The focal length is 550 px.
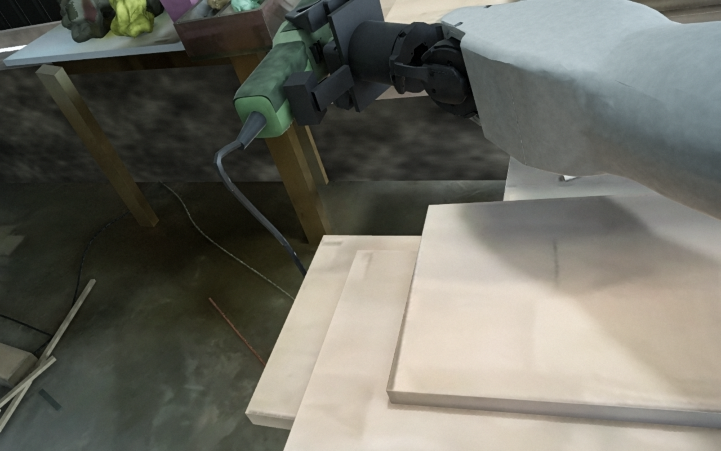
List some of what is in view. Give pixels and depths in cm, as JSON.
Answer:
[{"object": "sander cord", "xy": [265, 222], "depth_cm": 51.9}, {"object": "thin wood sticks", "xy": [23, 386], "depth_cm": 169.1}]

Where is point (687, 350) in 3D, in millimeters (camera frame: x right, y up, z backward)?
(207, -79, -346)

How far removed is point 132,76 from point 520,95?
2.04m

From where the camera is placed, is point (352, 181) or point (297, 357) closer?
point (297, 357)

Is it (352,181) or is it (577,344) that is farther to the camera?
(352,181)

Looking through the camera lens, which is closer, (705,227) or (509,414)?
(509,414)

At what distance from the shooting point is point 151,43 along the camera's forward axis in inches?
59.30

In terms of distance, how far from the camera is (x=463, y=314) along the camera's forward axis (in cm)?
41.0

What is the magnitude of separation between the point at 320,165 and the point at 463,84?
1663mm

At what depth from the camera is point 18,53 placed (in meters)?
1.78

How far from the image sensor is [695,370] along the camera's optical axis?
33.5 cm

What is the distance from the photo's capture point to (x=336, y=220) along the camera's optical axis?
1.96m

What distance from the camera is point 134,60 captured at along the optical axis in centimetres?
164.7

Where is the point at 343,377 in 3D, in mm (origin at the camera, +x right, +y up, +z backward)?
(-13, -116, -417)

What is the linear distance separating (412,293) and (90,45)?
1585 millimetres

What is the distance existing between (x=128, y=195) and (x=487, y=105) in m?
1.93

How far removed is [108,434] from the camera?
1516mm

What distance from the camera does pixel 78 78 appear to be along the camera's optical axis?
2.18 metres
